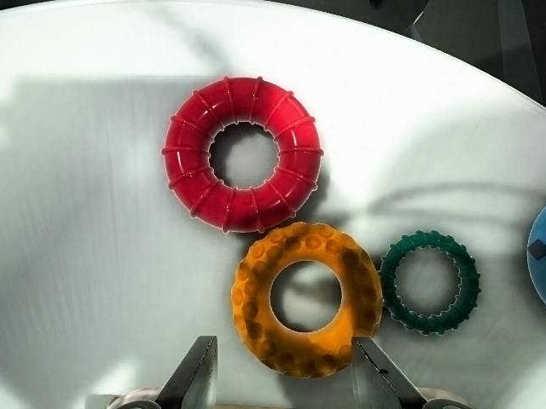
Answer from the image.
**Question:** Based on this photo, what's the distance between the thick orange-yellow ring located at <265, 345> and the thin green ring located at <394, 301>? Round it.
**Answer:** About 0.08 metres.

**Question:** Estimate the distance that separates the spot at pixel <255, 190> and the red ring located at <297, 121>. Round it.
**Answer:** Somewhere around 0.05 metres.

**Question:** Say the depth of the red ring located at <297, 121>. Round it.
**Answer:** 0.14 metres.

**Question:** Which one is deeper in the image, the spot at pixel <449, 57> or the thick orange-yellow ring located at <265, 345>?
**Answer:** The spot at pixel <449, 57> is farther.

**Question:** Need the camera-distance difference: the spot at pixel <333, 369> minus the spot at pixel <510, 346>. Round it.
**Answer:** About -0.03 metres.

